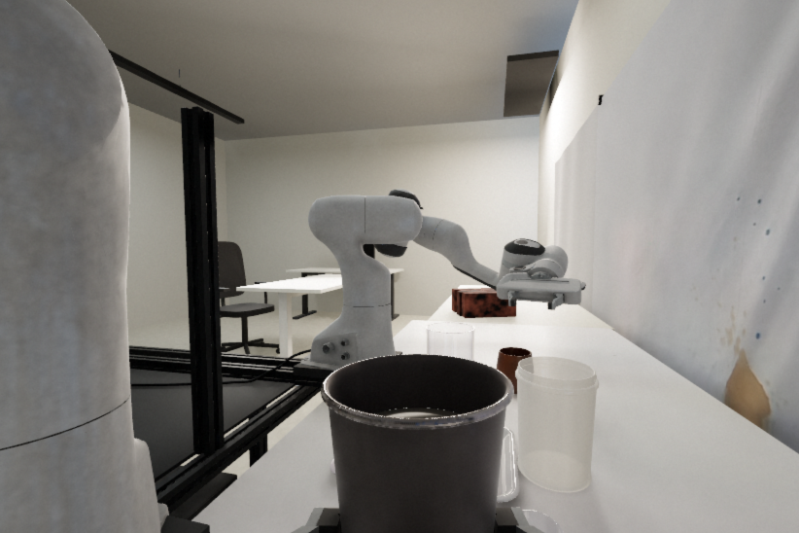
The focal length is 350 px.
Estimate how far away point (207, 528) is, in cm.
31.4
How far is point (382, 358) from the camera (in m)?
0.205
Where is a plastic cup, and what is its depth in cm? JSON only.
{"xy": [565, 383], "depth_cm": 41.6}
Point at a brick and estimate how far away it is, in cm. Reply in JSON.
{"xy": [474, 302], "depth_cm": 150.3}
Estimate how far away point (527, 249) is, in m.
0.978
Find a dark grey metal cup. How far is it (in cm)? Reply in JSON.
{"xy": [411, 421], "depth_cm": 12.5}
